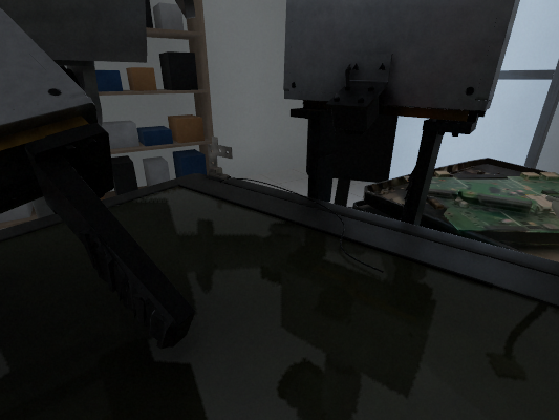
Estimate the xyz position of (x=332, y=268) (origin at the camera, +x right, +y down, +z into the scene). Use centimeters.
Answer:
(3.1, 3.4, 17.6)

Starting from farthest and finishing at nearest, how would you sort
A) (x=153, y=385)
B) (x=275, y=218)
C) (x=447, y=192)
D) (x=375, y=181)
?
(x=375, y=181) → (x=447, y=192) → (x=275, y=218) → (x=153, y=385)

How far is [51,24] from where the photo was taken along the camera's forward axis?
15.31 inches

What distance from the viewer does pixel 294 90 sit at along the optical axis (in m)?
0.243

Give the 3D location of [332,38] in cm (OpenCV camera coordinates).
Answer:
(3.7, -12.0, 21.4)

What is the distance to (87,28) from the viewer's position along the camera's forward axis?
16.34 inches

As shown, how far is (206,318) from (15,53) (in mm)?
139

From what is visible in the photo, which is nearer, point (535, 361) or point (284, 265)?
point (535, 361)

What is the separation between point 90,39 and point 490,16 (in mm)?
476

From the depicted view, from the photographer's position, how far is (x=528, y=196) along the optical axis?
1.016ft

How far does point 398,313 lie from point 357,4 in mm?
190

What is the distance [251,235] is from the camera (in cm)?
21.1

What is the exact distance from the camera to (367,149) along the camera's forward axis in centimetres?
139.5

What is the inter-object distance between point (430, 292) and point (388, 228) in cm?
6.8

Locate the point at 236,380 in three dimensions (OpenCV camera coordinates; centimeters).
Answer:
(-1.6, 6.2, 11.1)

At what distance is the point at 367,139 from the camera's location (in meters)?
1.378

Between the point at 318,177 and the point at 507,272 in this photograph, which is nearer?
the point at 507,272

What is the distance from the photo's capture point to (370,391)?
0.354 feet

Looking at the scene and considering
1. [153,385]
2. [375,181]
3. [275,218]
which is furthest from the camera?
[375,181]

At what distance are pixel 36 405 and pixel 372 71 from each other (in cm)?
23.5

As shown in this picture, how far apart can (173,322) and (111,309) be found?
68mm

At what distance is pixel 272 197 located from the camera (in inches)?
10.69

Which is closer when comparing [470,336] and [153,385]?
[153,385]
